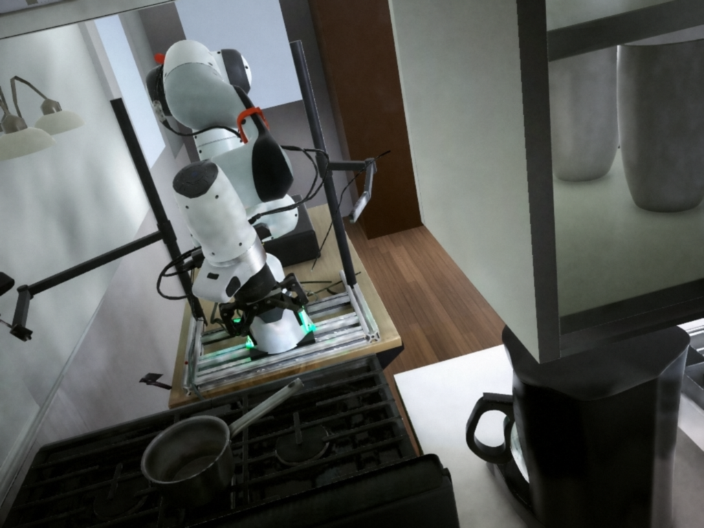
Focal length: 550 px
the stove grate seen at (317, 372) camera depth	1.2 metres
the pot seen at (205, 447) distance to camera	1.0 metres
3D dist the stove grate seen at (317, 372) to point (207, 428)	0.3 metres
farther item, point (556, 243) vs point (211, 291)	Point (211, 291)
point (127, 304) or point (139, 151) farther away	Point (127, 304)
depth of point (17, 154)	1.3 metres
